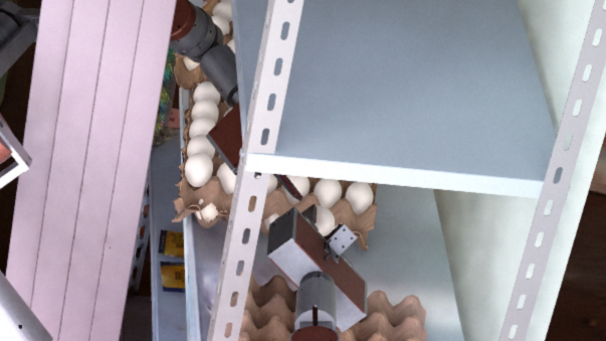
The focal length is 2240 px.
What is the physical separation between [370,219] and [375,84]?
1.572 feet

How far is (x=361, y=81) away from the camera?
2.897 m

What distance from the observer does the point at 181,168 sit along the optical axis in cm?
345.7

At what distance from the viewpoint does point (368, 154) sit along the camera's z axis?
2.764m

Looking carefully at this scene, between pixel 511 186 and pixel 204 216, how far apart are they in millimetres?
690

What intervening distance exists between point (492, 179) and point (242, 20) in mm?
428

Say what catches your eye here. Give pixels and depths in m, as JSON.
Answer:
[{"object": "egg trays", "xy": [205, 218], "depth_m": 3.340}]

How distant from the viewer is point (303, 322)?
9.230 ft

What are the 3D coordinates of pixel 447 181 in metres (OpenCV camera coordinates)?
(0.179, 0.014, 2.769)

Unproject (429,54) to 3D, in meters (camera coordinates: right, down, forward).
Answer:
(0.169, -0.154, 2.980)

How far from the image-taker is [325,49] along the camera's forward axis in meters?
2.946

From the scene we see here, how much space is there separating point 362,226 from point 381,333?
245 millimetres

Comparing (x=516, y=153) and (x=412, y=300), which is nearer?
(x=516, y=153)

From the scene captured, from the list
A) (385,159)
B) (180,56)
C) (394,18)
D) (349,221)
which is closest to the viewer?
(385,159)

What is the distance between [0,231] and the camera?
4893mm

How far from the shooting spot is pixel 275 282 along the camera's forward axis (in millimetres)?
3214

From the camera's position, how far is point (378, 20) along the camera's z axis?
3030mm

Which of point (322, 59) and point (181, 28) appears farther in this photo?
point (181, 28)
